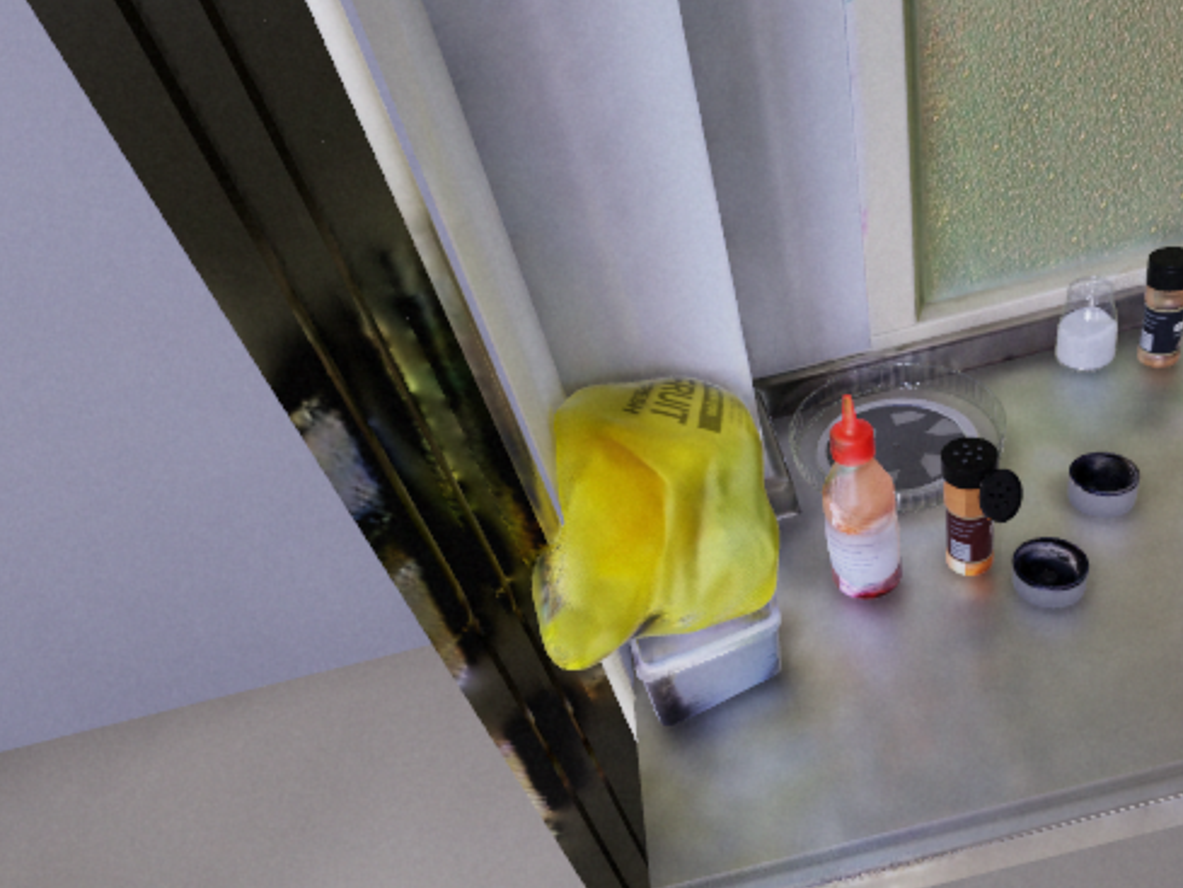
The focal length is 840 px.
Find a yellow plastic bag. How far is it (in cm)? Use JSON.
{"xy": [688, 523], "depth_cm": 55.9}
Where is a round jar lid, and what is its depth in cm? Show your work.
Pixel: (1063, 562)
Edges: (1011, 572), (1088, 572)
Apparent span = 1088 - 1011 = 77 px
Actual span ~ 5.6 cm
Depth = focal length * actual span / apparent span = 840 * 5.6 / 77 = 61.1 cm
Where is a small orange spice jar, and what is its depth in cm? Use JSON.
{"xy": [973, 540], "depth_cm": 65.1}
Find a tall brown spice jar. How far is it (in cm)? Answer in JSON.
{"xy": [1164, 337], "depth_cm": 81.1}
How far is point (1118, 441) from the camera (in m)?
0.764
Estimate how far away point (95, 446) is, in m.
1.400
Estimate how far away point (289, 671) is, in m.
1.775
